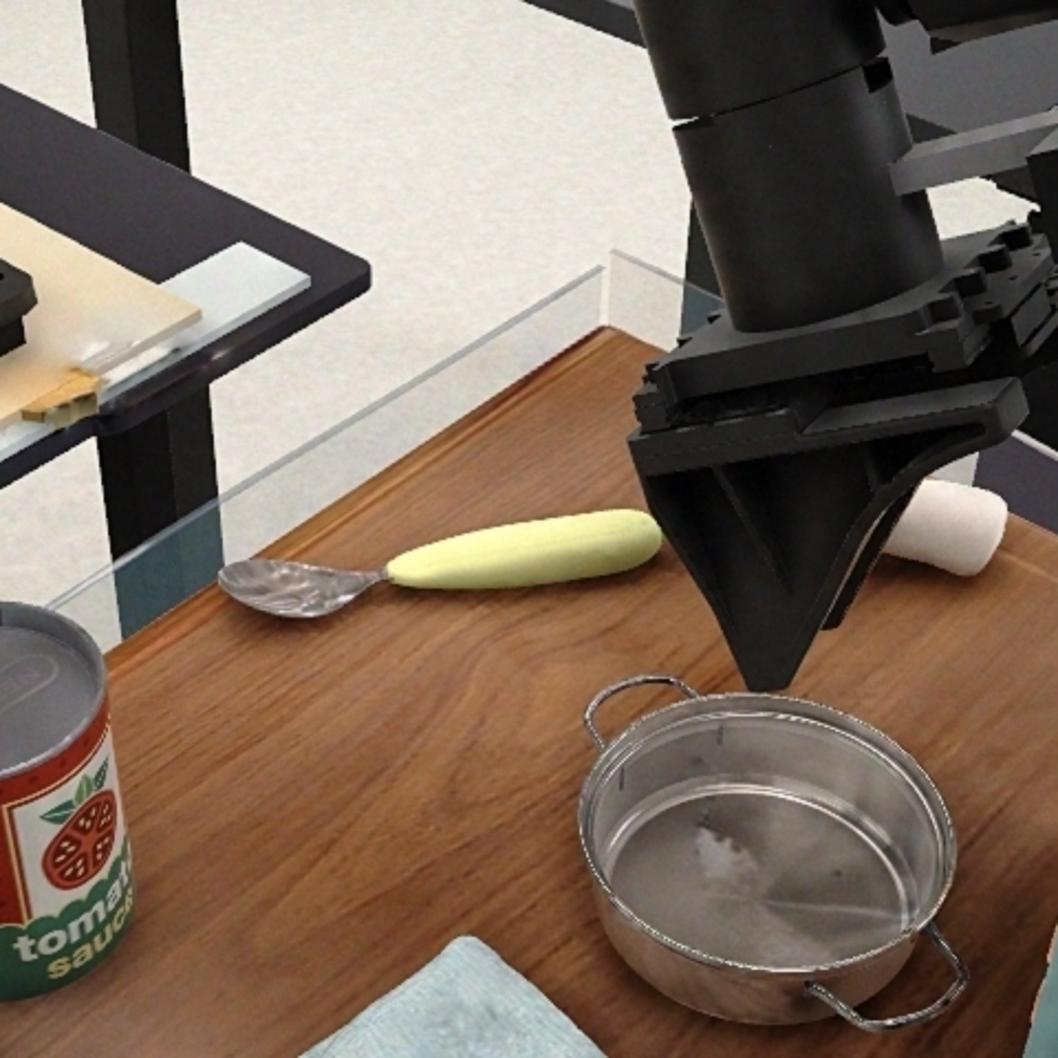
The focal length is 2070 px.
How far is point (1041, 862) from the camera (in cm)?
58.5
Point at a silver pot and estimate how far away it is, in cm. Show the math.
Location: (794, 873)
Edge pixels: (577, 841), (956, 864)
Size in pixels = √((956 − 577)² + (864 − 841)²) = 380 px
Actual size ≈ 10.0 cm
Depth = focal length × actual size / size in pixels = 2070 × 10.0 / 380 = 54.5 cm
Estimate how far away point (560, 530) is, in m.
0.672
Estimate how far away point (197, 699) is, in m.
0.629
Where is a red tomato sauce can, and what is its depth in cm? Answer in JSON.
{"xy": [12, 880], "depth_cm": 51.1}
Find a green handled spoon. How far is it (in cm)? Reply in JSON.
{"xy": [527, 545], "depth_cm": 66.6}
